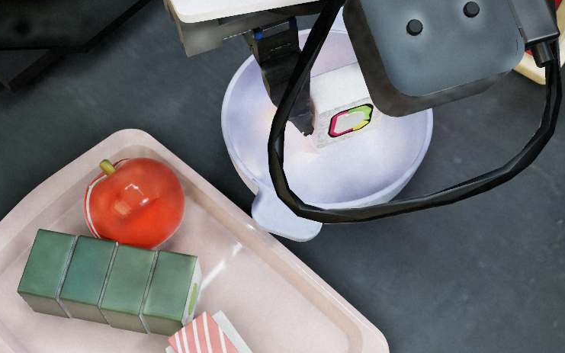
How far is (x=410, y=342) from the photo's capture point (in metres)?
0.452

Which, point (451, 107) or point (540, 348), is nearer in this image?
point (540, 348)

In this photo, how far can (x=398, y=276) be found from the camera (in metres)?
0.470

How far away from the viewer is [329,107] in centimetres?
39.3

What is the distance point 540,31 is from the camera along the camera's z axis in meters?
0.259

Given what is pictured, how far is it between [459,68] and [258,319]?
242mm

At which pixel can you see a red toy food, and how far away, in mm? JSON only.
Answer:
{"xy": [123, 199], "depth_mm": 428}

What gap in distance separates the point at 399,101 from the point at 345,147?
0.248 meters

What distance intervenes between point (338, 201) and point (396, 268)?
2.06 inches

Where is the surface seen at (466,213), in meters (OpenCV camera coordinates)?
(0.112, 0.023, 0.489)

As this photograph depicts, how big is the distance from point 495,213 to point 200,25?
0.250 metres

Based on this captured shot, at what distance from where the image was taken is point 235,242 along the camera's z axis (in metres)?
0.474

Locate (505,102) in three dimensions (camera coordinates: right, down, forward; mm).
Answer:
(146, -49, 525)

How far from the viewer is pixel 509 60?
0.835 ft

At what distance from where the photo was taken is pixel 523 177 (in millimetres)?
501

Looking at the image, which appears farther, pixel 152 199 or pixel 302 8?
pixel 152 199

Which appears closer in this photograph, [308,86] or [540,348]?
[308,86]

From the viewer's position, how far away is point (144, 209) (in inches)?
16.94
